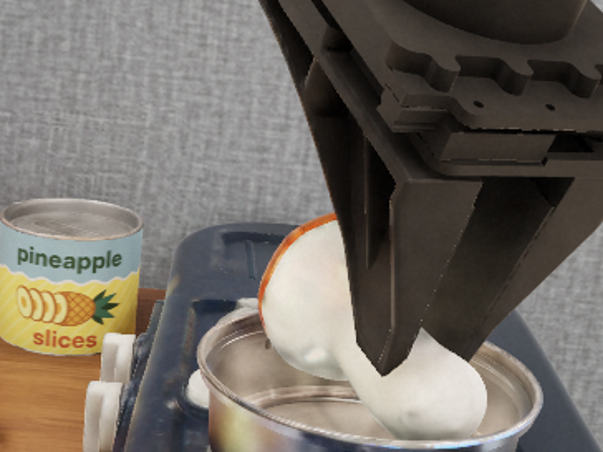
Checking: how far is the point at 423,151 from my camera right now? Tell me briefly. 27 centimeters.
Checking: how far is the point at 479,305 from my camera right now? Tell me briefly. 31 centimeters.
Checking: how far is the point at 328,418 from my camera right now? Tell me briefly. 37 centimeters.
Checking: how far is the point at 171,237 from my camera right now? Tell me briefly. 63 centimeters.
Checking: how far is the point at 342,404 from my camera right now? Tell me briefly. 38 centimeters.
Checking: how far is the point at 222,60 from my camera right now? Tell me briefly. 60 centimeters.
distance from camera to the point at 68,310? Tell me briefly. Somewhere near 52 centimeters.
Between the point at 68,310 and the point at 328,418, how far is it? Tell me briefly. Close to 19 centimeters.
